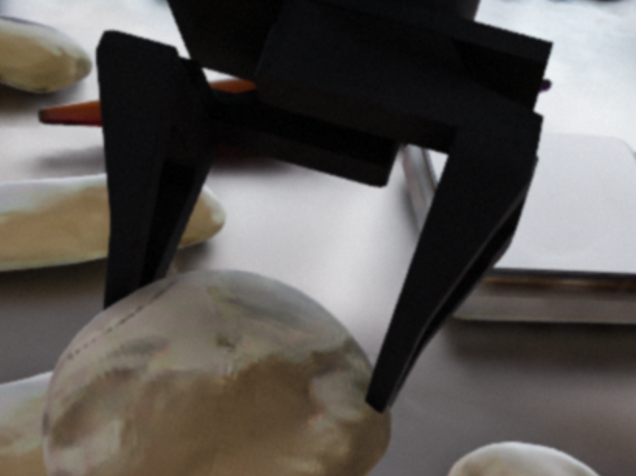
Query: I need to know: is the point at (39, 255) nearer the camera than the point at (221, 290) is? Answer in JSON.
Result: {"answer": false}
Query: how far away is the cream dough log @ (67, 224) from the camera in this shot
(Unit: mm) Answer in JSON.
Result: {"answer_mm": 554}
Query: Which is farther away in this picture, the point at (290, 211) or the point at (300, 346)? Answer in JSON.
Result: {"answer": "point at (290, 211)"}
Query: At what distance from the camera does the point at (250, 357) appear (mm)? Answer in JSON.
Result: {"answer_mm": 268}
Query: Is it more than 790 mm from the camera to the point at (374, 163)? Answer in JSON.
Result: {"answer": false}
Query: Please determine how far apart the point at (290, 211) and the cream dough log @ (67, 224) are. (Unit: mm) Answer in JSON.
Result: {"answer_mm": 125}
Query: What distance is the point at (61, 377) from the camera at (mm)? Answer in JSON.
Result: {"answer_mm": 269}
